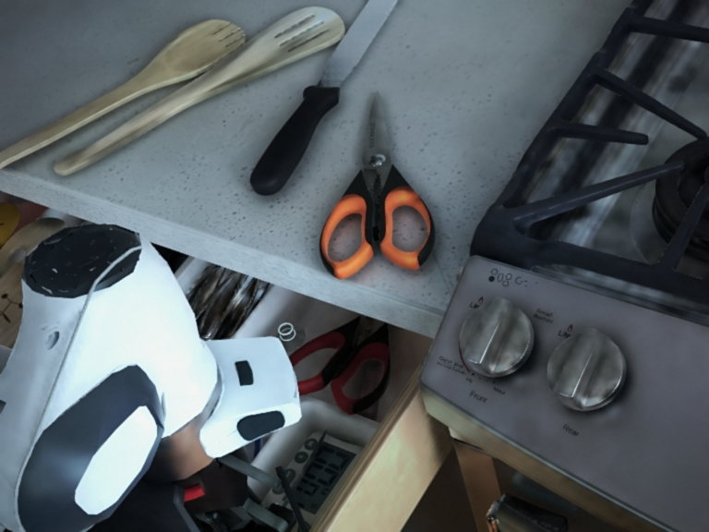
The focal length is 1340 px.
Distance from the red handled scissors near (x=371, y=347) to the orange handled scissors near (x=376, y=156)?
Answer: ~162 millimeters
Check whether the range knob near (x=579, y=371) lies at a greater depth than the orange handled scissors near (x=376, y=156).
Answer: no
Depth estimate for the light wooden utensil near (x=187, y=58), please.
Answer: ~1265 millimeters
What is the direct line distance between the light wooden utensil near (x=187, y=58) and the black handled knife near (x=303, y=121)?
Answer: ~177 millimeters
how far between the range knob near (x=579, y=371) and the point at (x=186, y=139)
Answer: ~468 millimeters
distance camera the black handled knife near (x=303, y=121)
Answer: ~1149 millimeters
Depth estimate for the red handled scissors near (x=371, y=347), please.
Answer: ~1136 millimeters
